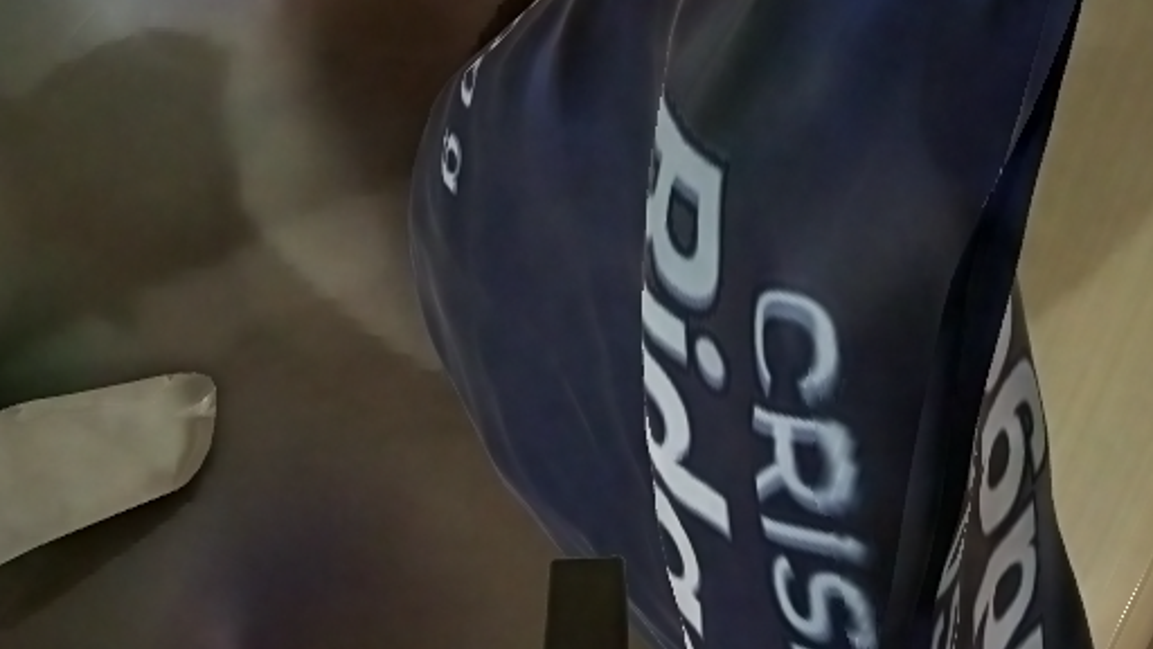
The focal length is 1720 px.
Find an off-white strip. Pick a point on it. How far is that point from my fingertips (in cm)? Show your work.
Where the fingertips would meet: pixel (938, 618), depth ≈ 17.2 cm
Off-white strip: pixel (55, 460), depth ≈ 44.5 cm
Forward = object depth - fingertip depth = 44.5 - 17.2 = 27.3 cm
Right of the fingertips ≈ -19.2 cm
Down from the fingertips ≈ -0.7 cm
Total distance = √(forward² + right² + down²) = √(27.3² + (-19.2)² + (-0.7)²) = 33.4 cm
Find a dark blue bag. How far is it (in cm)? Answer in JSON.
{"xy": [778, 237], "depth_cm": 21.2}
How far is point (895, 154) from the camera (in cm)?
19.6
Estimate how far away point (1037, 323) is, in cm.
50.3
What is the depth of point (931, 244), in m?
0.195
